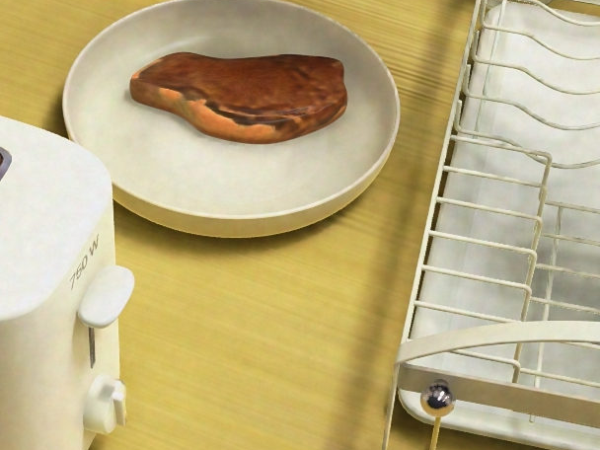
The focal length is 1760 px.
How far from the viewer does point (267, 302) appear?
3.379ft

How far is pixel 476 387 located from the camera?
0.891 m

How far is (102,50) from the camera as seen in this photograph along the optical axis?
1.143 meters

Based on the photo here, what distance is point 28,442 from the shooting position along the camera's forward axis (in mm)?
862

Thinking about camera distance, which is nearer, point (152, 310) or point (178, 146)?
point (152, 310)

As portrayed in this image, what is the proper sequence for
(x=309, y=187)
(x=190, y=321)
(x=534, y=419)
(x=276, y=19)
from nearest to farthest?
1. (x=534, y=419)
2. (x=190, y=321)
3. (x=309, y=187)
4. (x=276, y=19)

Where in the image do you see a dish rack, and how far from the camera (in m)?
(434,384), 0.884 m

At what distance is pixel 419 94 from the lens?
1168 millimetres

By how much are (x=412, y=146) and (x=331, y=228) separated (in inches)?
3.70

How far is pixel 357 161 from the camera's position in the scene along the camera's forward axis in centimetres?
111.0

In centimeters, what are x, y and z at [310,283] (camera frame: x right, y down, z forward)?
(0.6, 3.5, 104.2)

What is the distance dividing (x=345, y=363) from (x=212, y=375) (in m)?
0.076

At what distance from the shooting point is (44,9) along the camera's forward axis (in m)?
1.208

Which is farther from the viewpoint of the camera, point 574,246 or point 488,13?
point 488,13

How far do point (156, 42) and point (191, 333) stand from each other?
246 millimetres

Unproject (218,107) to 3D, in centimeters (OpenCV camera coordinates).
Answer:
(-5.2, -7.5, 111.1)

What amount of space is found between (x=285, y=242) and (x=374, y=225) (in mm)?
57

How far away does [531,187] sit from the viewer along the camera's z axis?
1092 mm
